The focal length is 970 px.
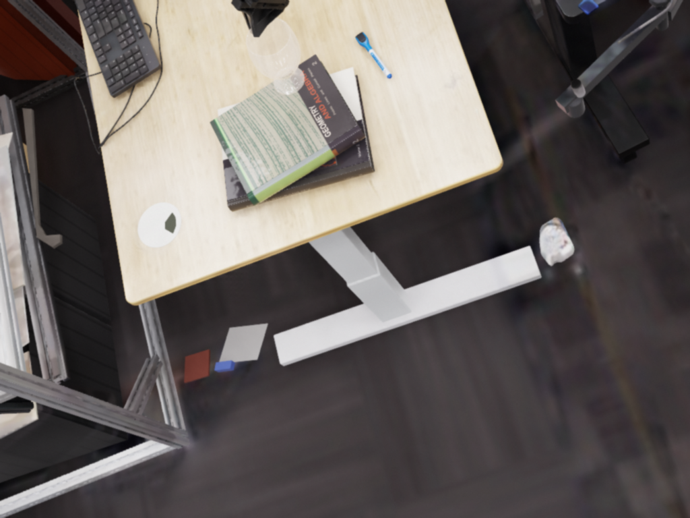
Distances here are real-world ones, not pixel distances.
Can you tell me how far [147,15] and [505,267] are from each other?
1.02 metres

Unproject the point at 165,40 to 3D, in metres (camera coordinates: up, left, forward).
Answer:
(0.457, 0.376, 2.041)

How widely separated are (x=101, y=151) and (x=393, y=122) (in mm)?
626

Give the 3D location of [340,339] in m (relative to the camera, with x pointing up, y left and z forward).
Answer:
(-0.202, 0.011, 2.448)

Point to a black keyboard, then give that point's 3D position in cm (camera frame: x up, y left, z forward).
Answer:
[106,32], at (48.2, 50.8, 207.1)

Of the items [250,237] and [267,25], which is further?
[250,237]

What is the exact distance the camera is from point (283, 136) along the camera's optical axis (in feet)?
5.89

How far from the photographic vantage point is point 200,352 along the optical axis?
2.60 meters

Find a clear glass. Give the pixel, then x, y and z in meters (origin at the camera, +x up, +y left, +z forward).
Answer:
(279,52), at (0.343, 0.110, 1.624)

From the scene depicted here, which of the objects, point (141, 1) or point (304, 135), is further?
point (141, 1)

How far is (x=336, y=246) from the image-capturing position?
1.98 meters

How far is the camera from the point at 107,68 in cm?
203.8

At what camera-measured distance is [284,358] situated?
2.48m

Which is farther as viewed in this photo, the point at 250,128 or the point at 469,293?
the point at 469,293

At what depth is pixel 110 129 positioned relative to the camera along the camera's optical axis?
2.01 meters

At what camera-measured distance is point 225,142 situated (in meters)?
1.83

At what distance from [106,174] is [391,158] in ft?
1.96

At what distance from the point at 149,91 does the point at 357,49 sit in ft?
1.47

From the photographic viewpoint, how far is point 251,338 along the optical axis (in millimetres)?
2573
